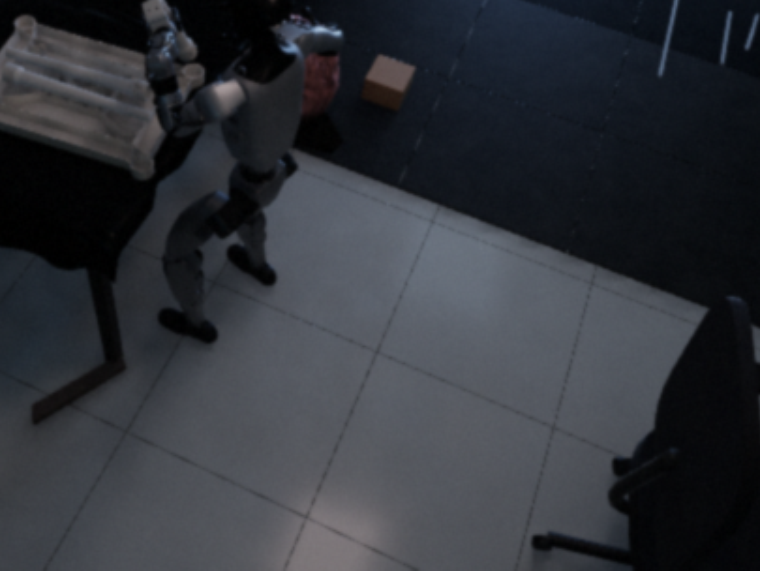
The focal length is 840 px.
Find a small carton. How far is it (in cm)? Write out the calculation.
Position in the image: (378, 89)
Edges: (379, 105), (396, 60)
Size in pixels = √((396 - 379)² + (105 - 60)²) = 48 px
Physical size ≈ 19.3 cm
Distance from the camera = focal length × physical size / size in pixels = 840 × 19.3 / 48 = 337.8 cm
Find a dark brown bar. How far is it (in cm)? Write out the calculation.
Position in the image: (59, 402)
Edges: (32, 415), (123, 360)
Size in pixels = √((123 - 32)² + (415 - 360)²) = 106 px
Physical size ≈ 31.4 cm
Distance from the camera = focal length × physical size / size in pixels = 840 × 31.4 / 106 = 248.8 cm
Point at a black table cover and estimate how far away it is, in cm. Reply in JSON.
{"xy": [68, 207], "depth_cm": 206.6}
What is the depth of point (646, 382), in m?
2.731
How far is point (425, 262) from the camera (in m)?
2.950
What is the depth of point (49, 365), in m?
2.628
